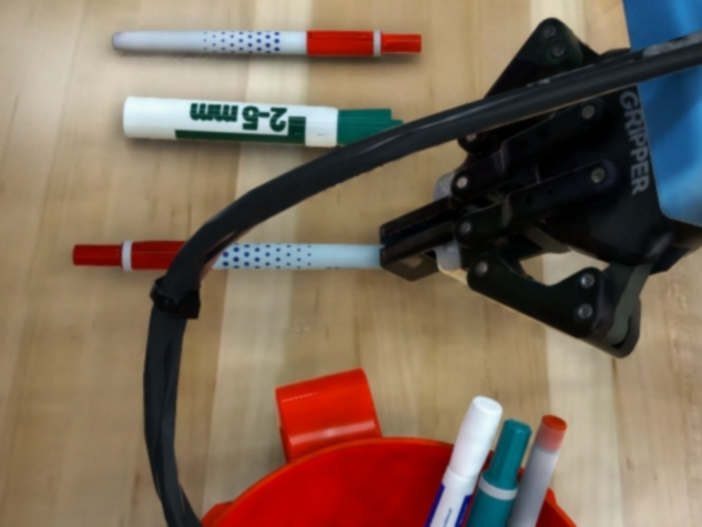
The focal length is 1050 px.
Q1. If I'm looking through this camera, how far away is the white marker at <475, 437>?
A1. The depth is 12.1 inches.

Q2. Length of the thick white marker at <185, 114>?
A2. 3.5 inches, roughly.

Q3. Not the length, the width: how wide is the thick white marker at <185, 114>?
A3. Maybe 0.7 inches.

